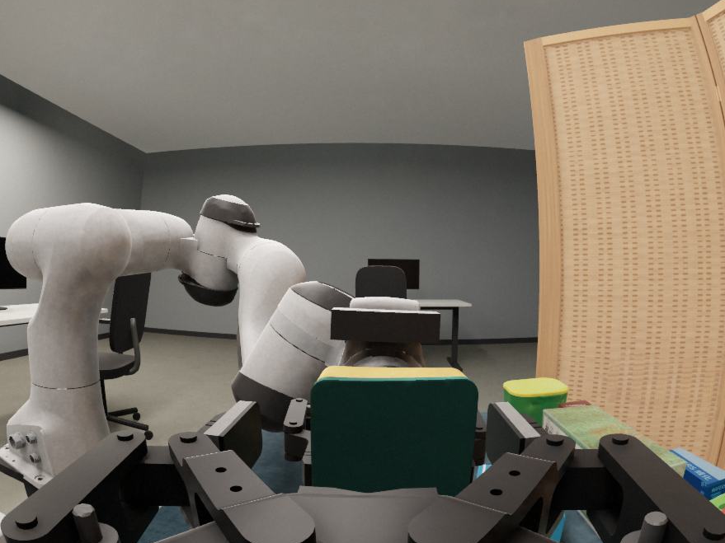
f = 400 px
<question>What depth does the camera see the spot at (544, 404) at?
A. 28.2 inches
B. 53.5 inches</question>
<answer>A. 28.2 inches</answer>
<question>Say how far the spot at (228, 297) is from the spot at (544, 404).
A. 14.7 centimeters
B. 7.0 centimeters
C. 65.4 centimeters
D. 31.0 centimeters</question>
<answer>C. 65.4 centimeters</answer>
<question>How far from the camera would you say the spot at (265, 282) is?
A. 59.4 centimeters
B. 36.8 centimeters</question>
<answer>A. 59.4 centimeters</answer>
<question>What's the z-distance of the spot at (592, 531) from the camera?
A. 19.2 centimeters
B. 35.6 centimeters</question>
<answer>B. 35.6 centimeters</answer>
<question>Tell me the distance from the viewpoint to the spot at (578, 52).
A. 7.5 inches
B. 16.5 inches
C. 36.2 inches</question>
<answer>C. 36.2 inches</answer>
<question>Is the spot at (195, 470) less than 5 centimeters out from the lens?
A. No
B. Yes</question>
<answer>A. No</answer>
